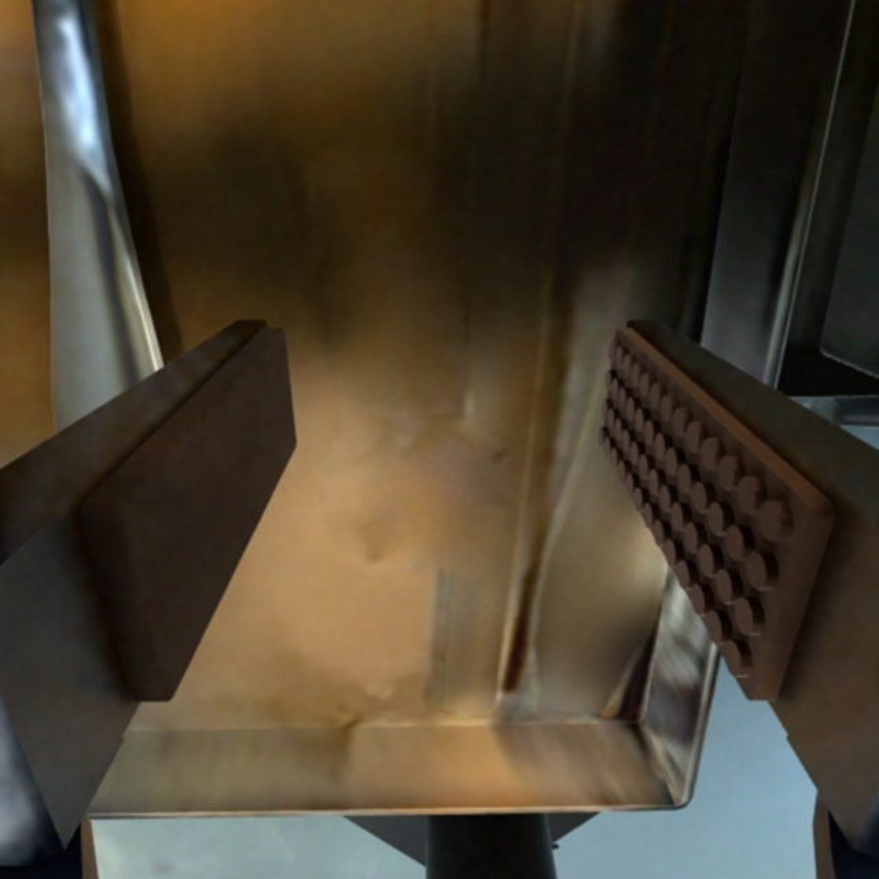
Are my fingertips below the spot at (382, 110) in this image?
Yes

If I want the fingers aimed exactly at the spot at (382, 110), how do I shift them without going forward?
Left: 1.1 centimeters and up: 4.1 centimeters

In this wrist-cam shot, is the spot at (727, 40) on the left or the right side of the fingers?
Right

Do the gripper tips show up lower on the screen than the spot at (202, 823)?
No

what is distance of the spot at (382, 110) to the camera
About 10.4 centimeters

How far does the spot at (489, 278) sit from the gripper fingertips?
About 2.8 centimeters

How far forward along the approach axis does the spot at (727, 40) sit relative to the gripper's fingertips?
About 2.5 centimeters

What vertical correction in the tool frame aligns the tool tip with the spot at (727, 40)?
Up: 5.1 centimeters

